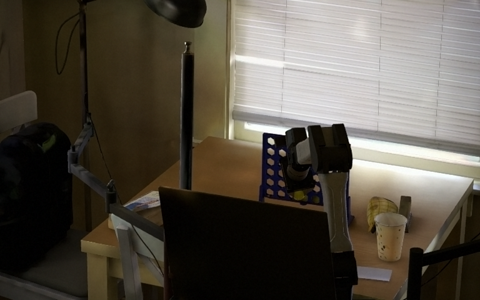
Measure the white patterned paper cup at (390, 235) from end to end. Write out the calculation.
Physical size: about 13.2 cm
Edges: (390, 213), (390, 261)
Apparent size = 261 - 213 = 48 px
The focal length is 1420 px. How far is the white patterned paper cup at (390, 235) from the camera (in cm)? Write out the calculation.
Distance from the camera = focal length * physical size / apparent size = 1420 * 13.2 / 48 = 390.5 cm
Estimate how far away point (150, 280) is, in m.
3.929
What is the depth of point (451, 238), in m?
4.421
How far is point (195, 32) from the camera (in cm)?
464.8
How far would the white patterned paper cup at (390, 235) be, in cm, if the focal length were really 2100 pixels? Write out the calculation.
Distance from the camera = focal length * physical size / apparent size = 2100 * 13.2 / 48 = 577.5 cm
